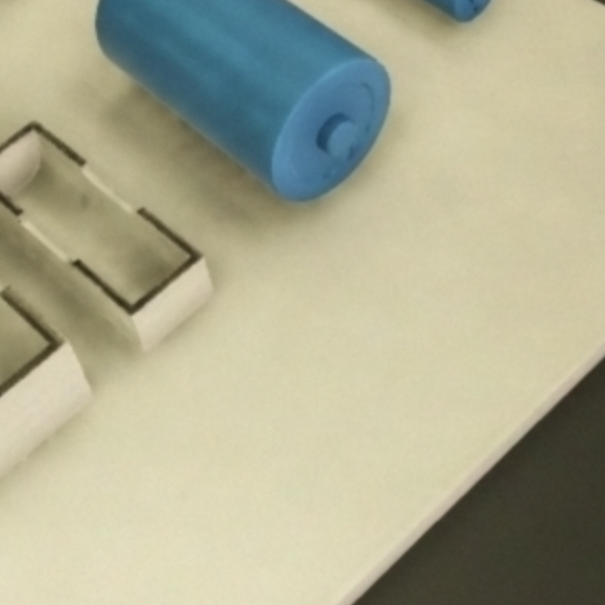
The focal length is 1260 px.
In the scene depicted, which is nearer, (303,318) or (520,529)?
(520,529)

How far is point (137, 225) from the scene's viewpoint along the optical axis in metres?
0.25

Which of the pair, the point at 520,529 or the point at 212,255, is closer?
the point at 520,529

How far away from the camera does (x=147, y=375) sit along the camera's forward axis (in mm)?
241

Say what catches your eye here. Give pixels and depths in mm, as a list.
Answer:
- large blue cylinder (170, 25): 252 mm

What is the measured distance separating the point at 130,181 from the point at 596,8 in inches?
4.30

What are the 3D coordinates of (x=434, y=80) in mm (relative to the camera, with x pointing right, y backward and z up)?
(28, -276, 48)

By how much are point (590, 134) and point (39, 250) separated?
11.5 centimetres

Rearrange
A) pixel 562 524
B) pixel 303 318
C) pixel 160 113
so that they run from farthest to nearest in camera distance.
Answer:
pixel 160 113
pixel 303 318
pixel 562 524

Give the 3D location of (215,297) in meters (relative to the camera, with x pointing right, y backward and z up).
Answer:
(-0.017, -0.250, 0.001)

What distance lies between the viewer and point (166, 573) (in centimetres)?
21.8

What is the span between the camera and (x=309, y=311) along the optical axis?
0.25 meters

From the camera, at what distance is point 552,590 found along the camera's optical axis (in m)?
0.22

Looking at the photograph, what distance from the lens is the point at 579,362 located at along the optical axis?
9.20 inches

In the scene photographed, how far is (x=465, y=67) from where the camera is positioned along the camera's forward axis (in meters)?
0.28

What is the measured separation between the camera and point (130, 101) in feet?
0.93

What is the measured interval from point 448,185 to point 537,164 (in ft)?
0.06

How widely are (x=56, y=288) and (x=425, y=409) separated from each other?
79 millimetres
